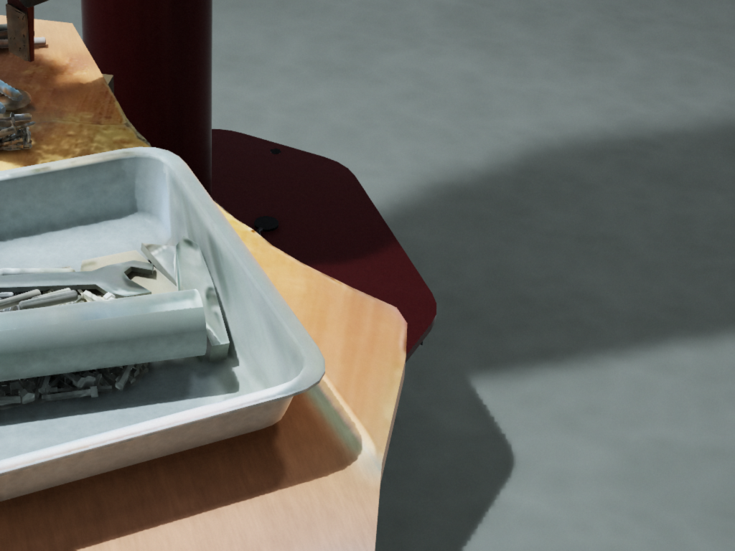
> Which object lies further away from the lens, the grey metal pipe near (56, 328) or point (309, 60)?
point (309, 60)
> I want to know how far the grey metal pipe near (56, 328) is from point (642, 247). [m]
1.59 m
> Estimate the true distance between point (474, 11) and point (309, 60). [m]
0.34 m
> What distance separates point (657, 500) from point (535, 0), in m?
1.30 m
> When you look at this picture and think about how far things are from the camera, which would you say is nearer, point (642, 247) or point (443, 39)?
point (642, 247)
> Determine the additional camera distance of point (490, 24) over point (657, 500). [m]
0.98 m
